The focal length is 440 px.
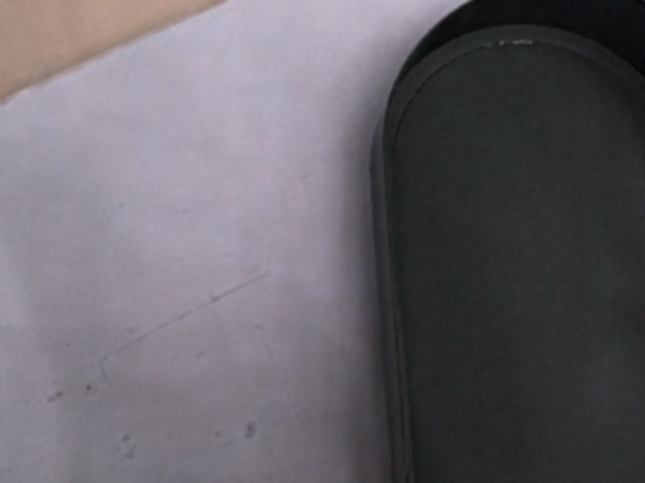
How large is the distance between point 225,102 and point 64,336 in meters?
0.135

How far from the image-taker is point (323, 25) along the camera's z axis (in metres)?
0.227

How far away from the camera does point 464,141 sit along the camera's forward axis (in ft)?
0.717

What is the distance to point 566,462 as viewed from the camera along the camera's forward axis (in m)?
0.197

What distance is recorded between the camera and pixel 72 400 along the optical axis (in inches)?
7.28

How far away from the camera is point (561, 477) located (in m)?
0.195

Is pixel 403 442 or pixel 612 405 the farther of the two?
pixel 612 405

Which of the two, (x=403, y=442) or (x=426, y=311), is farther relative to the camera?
(x=426, y=311)

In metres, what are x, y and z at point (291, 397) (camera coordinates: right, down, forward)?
(-0.015, 0.071, 0.194)

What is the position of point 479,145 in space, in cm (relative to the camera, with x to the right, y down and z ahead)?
(7.4, -4.5, 21.9)

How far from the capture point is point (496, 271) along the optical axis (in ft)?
0.685

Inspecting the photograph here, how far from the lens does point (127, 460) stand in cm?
18.3

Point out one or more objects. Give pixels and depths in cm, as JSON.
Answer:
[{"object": "black key holder stand", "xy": [482, 160], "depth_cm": 21.8}]

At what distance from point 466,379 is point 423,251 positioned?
2.38 inches

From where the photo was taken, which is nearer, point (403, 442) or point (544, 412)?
point (403, 442)

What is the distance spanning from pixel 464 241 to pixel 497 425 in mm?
83

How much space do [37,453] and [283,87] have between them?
0.206 meters

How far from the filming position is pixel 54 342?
18.8 centimetres
